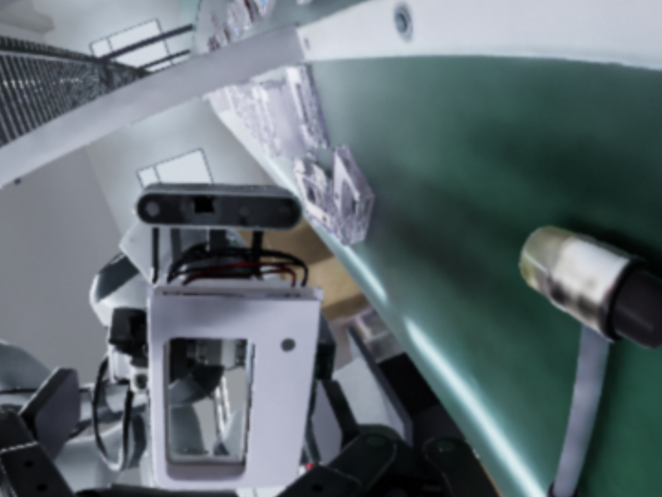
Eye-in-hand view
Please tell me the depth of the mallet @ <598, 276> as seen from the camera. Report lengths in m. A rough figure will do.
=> 0.13 meters
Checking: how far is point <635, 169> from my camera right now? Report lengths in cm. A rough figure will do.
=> 13 centimeters
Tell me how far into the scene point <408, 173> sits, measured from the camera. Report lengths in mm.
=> 324 millimeters
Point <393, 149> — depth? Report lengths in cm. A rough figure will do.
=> 33 centimeters
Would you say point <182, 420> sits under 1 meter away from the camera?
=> Yes
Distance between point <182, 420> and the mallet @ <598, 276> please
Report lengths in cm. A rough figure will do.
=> 62 centimeters
